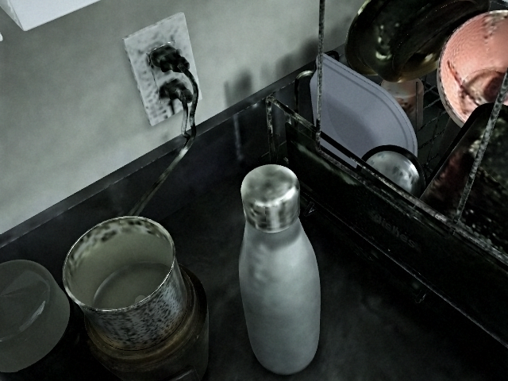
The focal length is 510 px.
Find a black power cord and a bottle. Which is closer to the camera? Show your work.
Black power cord: pixel (164, 62), depth ≈ 52.6 cm
Bottle: pixel (288, 260), depth ≈ 38.2 cm
Comparison: 38.2 < 52.6
Closer: bottle
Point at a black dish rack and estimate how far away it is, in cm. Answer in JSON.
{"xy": [394, 234], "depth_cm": 50.8}
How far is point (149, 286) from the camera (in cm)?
45.5
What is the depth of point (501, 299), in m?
0.430
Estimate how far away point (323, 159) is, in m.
0.539
